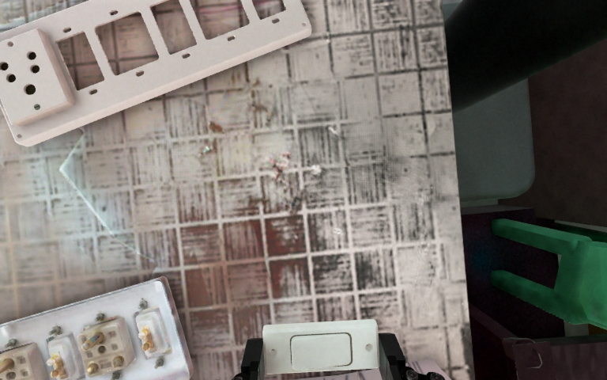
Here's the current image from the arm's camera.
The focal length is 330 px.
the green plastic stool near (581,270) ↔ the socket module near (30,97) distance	811 millimeters
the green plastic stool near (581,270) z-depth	601 millimeters
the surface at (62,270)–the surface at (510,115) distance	892 millimeters
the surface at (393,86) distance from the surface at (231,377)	261 millimeters
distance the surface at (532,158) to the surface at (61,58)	905 millimeters
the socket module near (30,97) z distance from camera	230 millimeters
